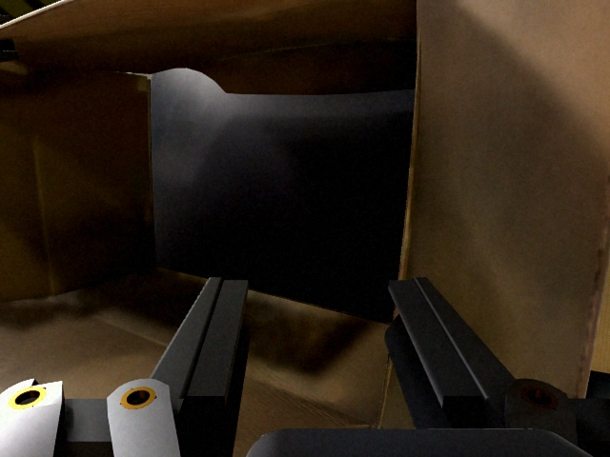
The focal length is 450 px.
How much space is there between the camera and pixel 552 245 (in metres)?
0.165

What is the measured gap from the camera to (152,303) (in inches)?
21.32

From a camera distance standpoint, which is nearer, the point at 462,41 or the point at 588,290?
the point at 588,290

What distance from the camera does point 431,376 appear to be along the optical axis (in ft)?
0.325

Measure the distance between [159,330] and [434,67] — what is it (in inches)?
14.34

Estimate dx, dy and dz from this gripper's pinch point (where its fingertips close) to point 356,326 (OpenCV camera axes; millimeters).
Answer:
(50, 77, 333)

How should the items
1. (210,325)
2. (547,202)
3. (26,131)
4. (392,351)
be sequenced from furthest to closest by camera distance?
1. (26,131)
2. (547,202)
3. (392,351)
4. (210,325)

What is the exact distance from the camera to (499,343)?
199 mm

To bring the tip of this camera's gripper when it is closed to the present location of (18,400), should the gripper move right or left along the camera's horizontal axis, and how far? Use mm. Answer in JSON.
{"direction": "left", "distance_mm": 56}

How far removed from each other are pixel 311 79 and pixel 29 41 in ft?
1.147

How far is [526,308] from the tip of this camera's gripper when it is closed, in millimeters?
90

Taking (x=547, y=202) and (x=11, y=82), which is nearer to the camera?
(x=547, y=202)

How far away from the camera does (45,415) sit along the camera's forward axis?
76 mm

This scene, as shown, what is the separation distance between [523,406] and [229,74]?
26.26 inches

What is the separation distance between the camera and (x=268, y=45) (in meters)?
0.464

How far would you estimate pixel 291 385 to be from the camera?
366 mm

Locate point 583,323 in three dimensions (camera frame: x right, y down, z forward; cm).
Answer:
(8.9, 3.0, 14.8)

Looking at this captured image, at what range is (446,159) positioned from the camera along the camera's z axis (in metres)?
0.243

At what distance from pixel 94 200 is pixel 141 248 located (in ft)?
0.338

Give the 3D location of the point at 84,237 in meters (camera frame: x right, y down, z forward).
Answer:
(-0.290, 0.012, 0.588)

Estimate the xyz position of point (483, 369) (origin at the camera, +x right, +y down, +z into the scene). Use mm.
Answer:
(38, 30, 98)

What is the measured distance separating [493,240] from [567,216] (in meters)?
0.049

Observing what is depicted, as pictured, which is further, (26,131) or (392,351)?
(26,131)

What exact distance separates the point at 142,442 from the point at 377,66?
54.9cm

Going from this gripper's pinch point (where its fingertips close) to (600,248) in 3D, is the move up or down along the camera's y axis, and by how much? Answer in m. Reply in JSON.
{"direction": "up", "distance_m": 0.020}

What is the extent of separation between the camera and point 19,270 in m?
0.526

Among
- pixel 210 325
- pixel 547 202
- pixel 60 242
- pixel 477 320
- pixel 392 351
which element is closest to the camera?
pixel 210 325
